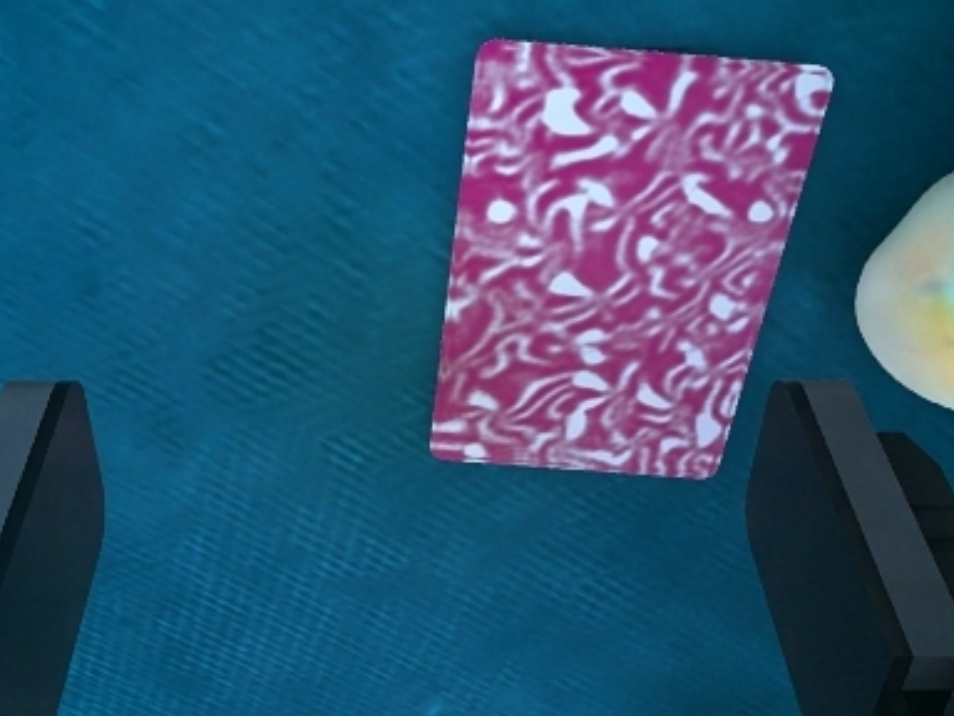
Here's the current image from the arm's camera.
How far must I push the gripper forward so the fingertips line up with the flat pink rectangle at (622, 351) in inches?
3
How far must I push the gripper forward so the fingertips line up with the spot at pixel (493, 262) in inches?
3
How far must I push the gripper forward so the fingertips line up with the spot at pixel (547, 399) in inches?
3
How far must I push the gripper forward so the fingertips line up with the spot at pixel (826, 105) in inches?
3
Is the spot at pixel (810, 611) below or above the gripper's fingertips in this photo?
below
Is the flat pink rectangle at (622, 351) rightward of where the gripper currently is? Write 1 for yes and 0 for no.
1
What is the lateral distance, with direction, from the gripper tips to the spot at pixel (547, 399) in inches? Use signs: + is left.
-1
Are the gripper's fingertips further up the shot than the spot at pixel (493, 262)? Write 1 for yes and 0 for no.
0
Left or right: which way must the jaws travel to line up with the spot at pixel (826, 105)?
right
